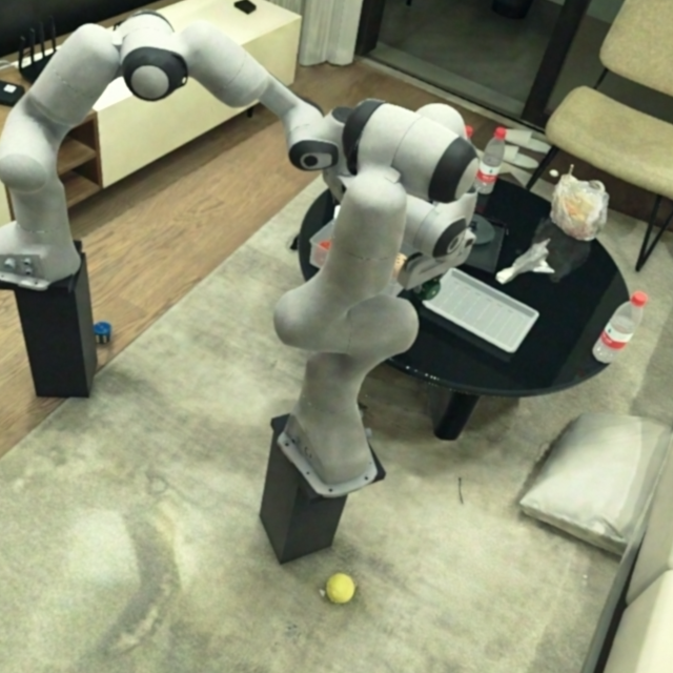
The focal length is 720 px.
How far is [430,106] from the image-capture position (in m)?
1.151

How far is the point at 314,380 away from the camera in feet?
4.362

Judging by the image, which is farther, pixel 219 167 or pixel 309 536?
pixel 219 167

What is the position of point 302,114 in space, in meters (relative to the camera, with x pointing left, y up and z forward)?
(0.077, 0.501, 1.602)

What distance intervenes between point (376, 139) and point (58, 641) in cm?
125.6

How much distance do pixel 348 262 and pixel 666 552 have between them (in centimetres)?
99.2

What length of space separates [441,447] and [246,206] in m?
1.212

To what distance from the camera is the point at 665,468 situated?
6.249 feet

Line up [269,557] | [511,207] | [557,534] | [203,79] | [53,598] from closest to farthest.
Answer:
[203,79] < [53,598] < [269,557] < [557,534] < [511,207]

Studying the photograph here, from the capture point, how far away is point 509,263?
203.6 cm

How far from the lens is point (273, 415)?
2055mm

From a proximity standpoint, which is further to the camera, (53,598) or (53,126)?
(53,598)

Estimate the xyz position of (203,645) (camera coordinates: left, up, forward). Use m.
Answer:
(0.293, -0.680, 1.602)

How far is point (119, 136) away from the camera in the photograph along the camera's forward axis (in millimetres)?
2403

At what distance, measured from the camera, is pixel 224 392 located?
2.083m

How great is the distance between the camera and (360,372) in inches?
50.91

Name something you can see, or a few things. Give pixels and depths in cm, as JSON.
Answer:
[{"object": "water bottle", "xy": [606, 343], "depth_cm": 177.4}, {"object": "black router", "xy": [28, 69], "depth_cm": 229.4}, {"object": "cushion", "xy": [599, 490], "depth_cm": 188.5}, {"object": "translucent box lid", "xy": [496, 326], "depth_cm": 184.6}, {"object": "beige chair", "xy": [625, 142], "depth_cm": 273.6}, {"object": "white plastic bag", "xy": [583, 222], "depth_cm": 211.8}]

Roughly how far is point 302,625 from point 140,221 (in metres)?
1.523
